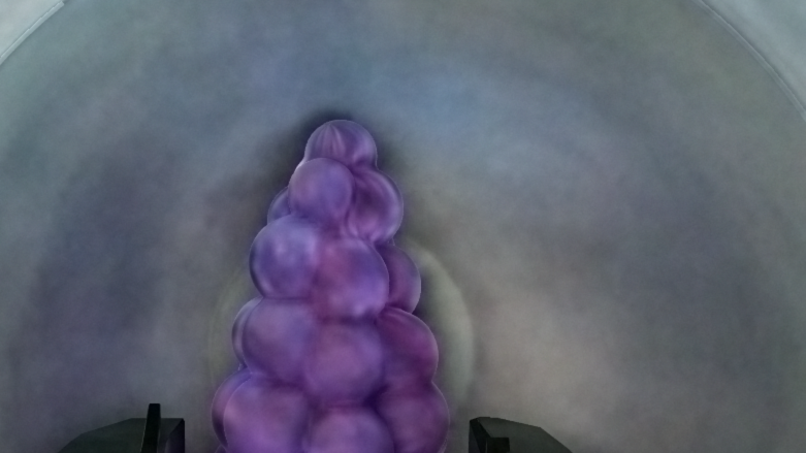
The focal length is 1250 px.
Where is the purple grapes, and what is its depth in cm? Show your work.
Location: (344, 363)
Edge pixels: (238, 360), (435, 339)
Apparent size = √((435 - 238)² + (360 - 339)²) = 198 px
True size ≈ 3.3 cm
Distance = focal length × true size / apparent size = 1250 × 3.3 / 198 = 20.8 cm
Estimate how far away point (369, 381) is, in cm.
19.6
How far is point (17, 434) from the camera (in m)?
0.21
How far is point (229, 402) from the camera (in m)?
0.20
